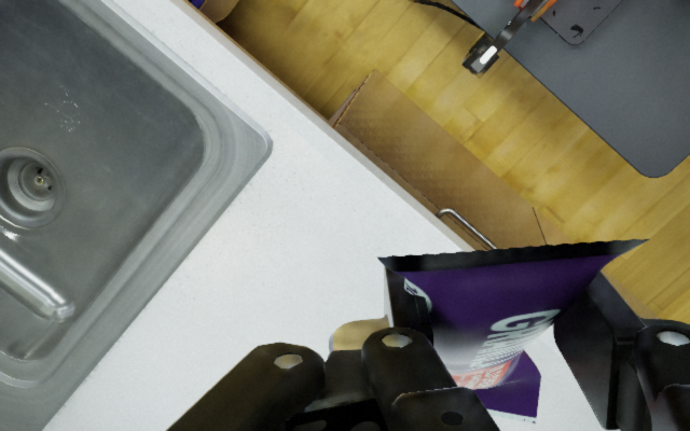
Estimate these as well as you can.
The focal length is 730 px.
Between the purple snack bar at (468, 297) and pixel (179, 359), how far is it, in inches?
31.1 in.

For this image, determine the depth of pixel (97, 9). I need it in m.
0.754 m.

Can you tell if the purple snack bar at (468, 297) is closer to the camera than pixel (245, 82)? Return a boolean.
True

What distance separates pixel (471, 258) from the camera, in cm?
13.5 cm.

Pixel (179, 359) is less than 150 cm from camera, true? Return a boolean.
True

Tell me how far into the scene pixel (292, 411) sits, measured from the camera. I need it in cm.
11.2 cm.

